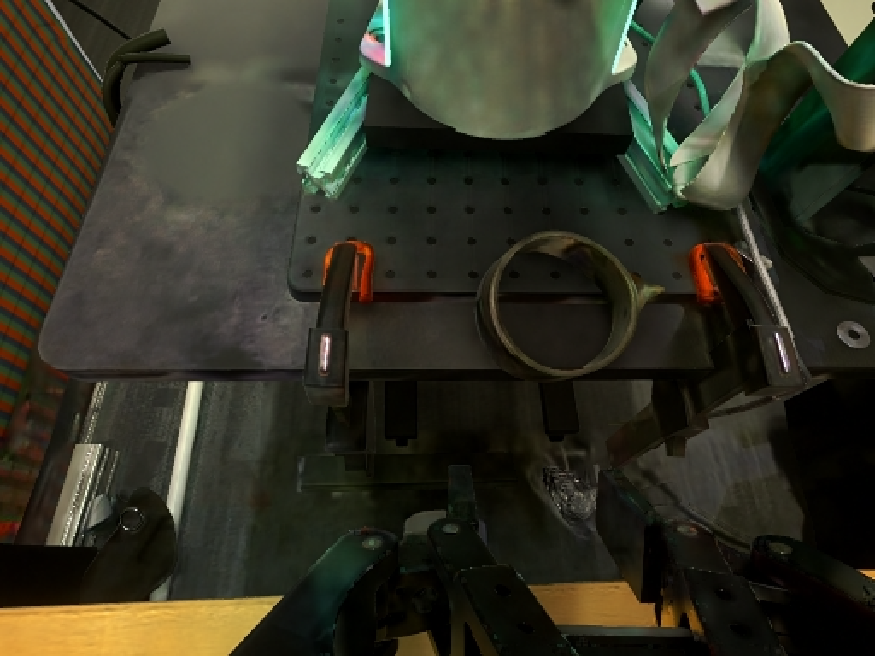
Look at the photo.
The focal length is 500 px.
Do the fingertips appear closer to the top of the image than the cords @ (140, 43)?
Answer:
No.
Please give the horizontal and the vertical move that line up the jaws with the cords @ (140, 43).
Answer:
Adjust 260 millimetres left and 249 millimetres up.
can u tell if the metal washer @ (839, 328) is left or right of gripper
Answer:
Hmm, right.
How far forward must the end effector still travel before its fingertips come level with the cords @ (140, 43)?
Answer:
Approximately 253 millimetres.
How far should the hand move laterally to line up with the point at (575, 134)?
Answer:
Should be 57 millimetres right.
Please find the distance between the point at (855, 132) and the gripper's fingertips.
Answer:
Around 202 millimetres, I'd say.
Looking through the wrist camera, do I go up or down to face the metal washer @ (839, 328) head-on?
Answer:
The answer is up.
